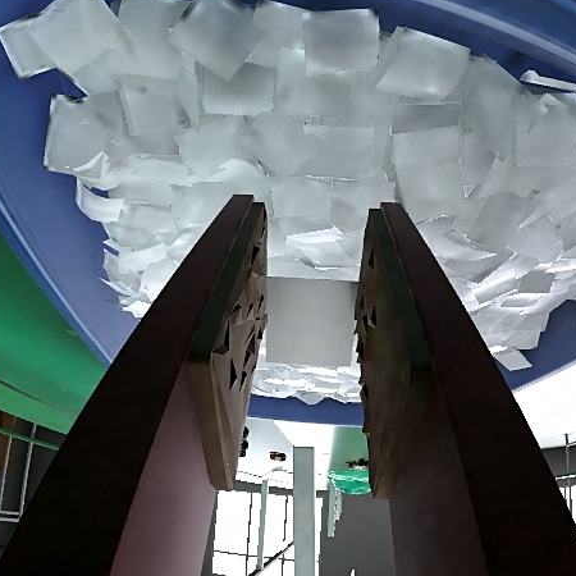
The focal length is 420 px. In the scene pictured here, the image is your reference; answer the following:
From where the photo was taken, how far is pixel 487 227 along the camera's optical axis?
4.42 inches

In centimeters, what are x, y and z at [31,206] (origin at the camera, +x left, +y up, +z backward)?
(7.9, 2.4, -11.1)

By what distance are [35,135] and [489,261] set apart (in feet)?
0.475

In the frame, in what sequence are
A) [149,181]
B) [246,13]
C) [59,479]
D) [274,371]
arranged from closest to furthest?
1. [59,479]
2. [246,13]
3. [149,181]
4. [274,371]

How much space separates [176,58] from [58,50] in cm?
2.8

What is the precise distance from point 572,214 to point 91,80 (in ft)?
0.474

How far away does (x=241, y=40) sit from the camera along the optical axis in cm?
7.7

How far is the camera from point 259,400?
1.087 feet

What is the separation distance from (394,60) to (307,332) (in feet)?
0.195

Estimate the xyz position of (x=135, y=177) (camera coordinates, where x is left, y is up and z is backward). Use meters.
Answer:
(0.045, 0.032, -0.116)

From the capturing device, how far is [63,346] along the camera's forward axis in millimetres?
335

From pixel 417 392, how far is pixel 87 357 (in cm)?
38.2

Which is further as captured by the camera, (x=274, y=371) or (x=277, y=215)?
(x=274, y=371)

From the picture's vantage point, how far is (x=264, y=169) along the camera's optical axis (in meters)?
0.114

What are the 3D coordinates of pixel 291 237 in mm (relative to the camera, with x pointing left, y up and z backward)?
(-1, 16, -134)

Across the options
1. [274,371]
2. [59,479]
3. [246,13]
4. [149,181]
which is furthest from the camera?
[274,371]

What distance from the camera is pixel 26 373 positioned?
1.498 feet

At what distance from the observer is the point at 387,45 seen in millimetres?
78

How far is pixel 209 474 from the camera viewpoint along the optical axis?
43 millimetres

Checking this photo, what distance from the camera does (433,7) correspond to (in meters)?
0.073

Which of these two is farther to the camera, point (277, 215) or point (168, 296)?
point (277, 215)

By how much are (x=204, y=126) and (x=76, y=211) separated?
0.065 m
